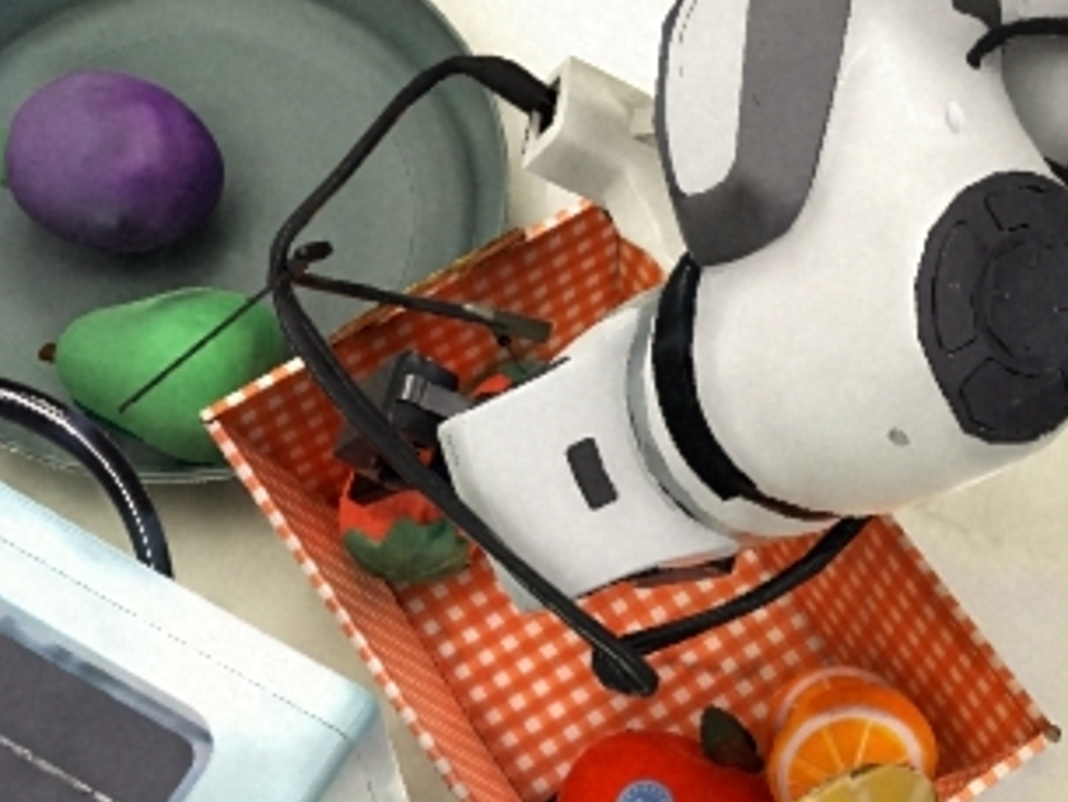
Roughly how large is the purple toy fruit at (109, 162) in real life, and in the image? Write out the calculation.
Real size ≈ 7.4 cm
Opposite edges: (38, 91), (181, 234)
Size in the image = sqrt((181 - 38)^2 + (234 - 91)^2) = 202 px
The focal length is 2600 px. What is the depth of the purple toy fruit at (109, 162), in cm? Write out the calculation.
Depth = focal length * real size / size in the image = 2600 * 7.4 / 202 = 95.2 cm
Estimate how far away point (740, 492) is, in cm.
75.2
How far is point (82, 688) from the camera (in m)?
0.918
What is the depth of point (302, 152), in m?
1.050
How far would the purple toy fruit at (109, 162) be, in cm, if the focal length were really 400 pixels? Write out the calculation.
Depth = focal length * real size / size in the image = 400 * 7.4 / 202 = 14.7 cm
